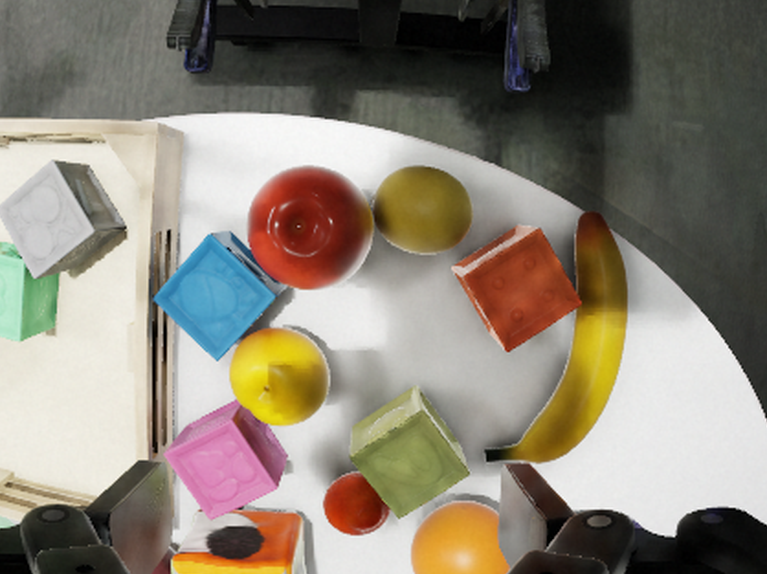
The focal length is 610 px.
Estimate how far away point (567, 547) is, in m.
0.080
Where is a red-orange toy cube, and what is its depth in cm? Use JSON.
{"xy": [518, 305], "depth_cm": 34.8}
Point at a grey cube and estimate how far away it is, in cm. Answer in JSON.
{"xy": [46, 224], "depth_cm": 34.7}
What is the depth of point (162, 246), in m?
0.370
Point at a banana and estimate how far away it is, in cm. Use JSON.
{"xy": [593, 244], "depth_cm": 36.8}
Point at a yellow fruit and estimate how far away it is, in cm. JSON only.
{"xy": [279, 354], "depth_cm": 34.8}
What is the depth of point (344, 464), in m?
0.406
